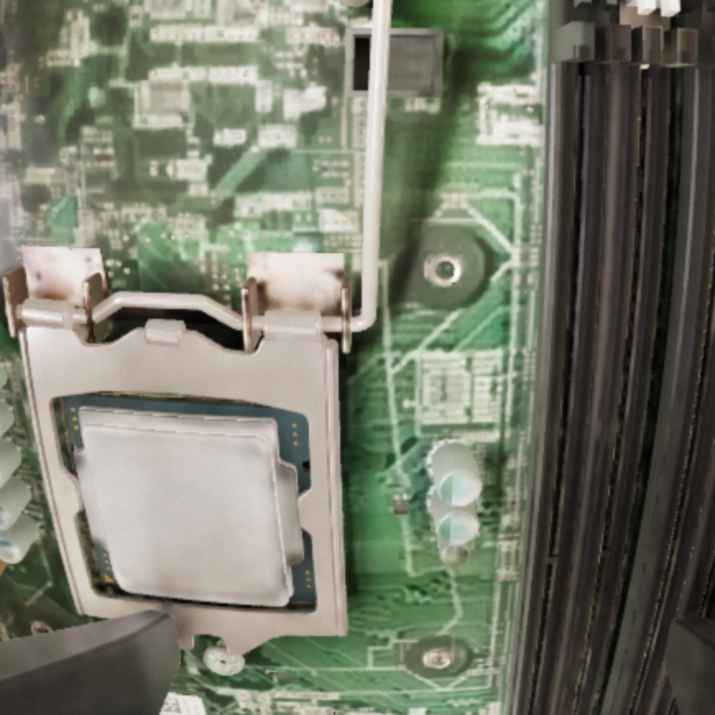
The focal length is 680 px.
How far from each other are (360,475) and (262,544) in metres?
0.018

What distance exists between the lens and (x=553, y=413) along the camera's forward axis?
92mm

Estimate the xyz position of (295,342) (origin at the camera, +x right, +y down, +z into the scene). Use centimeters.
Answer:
(-0.8, -0.2, 9.0)

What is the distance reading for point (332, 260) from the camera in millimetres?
92

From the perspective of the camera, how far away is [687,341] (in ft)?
0.291

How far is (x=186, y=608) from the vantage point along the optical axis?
108 mm

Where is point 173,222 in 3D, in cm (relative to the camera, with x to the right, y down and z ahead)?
(-2.6, -1.8, 9.1)

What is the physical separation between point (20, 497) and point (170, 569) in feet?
0.090

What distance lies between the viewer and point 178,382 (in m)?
0.093

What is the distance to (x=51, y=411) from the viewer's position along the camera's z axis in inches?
3.77

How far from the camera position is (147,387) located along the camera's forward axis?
0.093 metres

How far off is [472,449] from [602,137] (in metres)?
0.050

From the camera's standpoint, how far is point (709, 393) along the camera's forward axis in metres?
0.091

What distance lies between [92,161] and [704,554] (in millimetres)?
112

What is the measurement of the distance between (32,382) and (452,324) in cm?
6.2

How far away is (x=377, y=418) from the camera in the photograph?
0.331ft

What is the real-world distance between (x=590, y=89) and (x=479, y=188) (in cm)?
2.0

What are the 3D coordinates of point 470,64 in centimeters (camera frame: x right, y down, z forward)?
(1.4, -3.8, 8.1)
